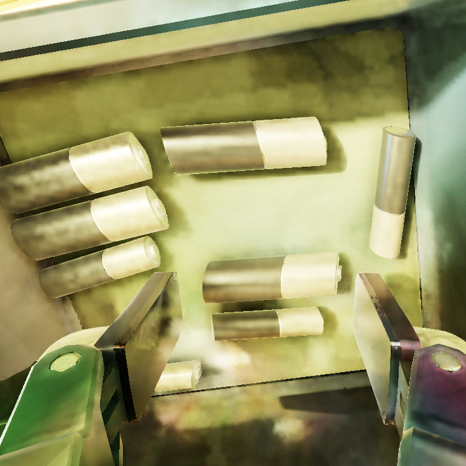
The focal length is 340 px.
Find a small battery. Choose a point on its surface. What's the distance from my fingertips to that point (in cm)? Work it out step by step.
Where the fingertips would meet: pixel (268, 295), depth: about 11.3 cm
Small battery: pixel (397, 157), depth: about 10.7 cm
Ahead = object depth - fingertip depth = 10.7 - 11.3 = -0.6 cm
Right of the fingertips: about 4.0 cm
Down from the fingertips: about -4.5 cm
Straight-line distance = sqrt(ahead^2 + right^2 + down^2) = sqrt((-0.6)^2 + 4.0^2 + (-4.5)^2) = 6.1 cm
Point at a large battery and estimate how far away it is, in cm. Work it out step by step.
Pixel: (287, 281)
Edge pixels: (202, 282), (341, 273)
Size in pixels = sqrt((341 - 202)^2 + (282 - 273)^2) = 139 px
Real size: about 4.9 cm
Depth = focal length * real size / size in pixels = 340 * 4.9 / 139 = 12.0 cm
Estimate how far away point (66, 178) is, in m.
0.107
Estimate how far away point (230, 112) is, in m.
0.113
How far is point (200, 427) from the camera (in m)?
0.140
